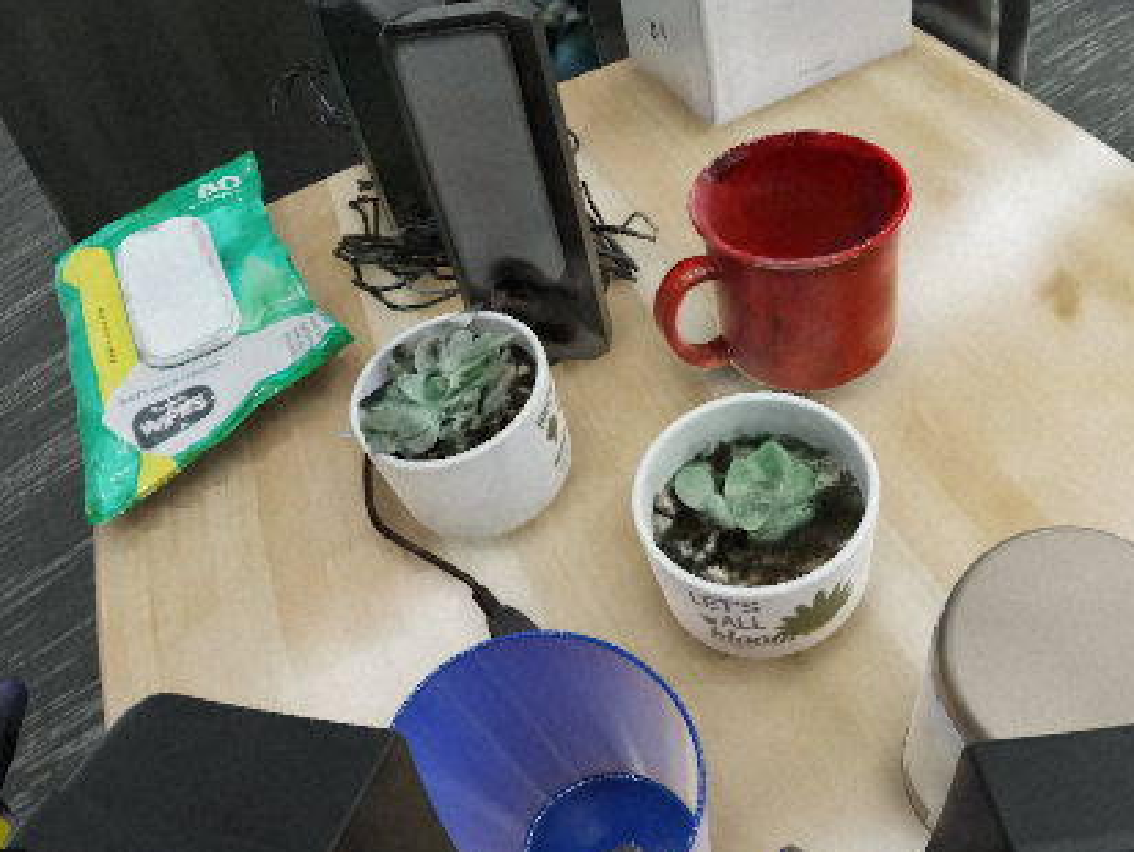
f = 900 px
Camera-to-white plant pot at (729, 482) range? about 295 millimetres
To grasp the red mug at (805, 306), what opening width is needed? about 86 millimetres
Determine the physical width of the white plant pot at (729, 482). about 76 millimetres
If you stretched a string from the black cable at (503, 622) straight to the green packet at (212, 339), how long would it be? about 234 millimetres
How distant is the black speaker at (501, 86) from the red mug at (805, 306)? about 143 millimetres
